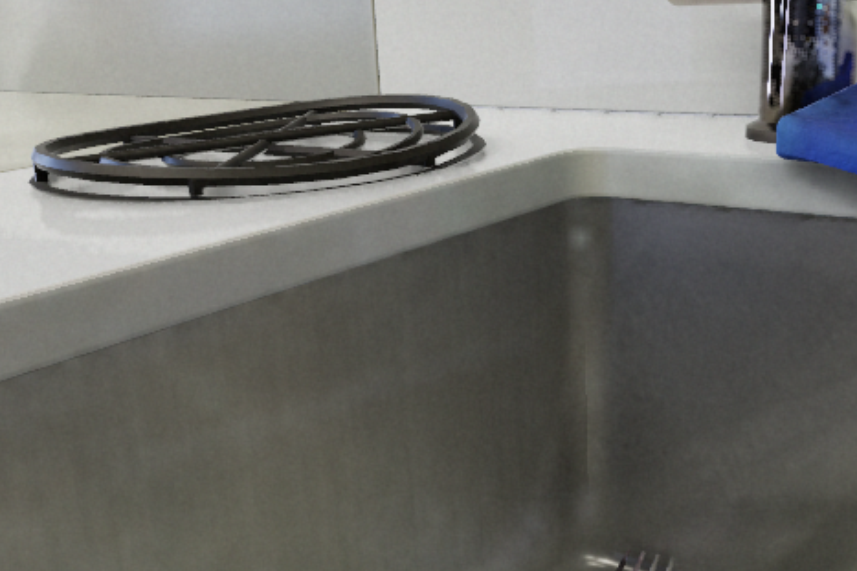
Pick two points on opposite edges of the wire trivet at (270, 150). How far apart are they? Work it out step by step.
True size ≈ 15.9 cm
Edge pixels: (29, 181), (478, 124)
Size in pixels = √((478 - 29)² + (181 - 124)²) = 453 px
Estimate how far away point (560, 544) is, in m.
0.47
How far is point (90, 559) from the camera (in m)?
0.30
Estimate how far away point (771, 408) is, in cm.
42.1
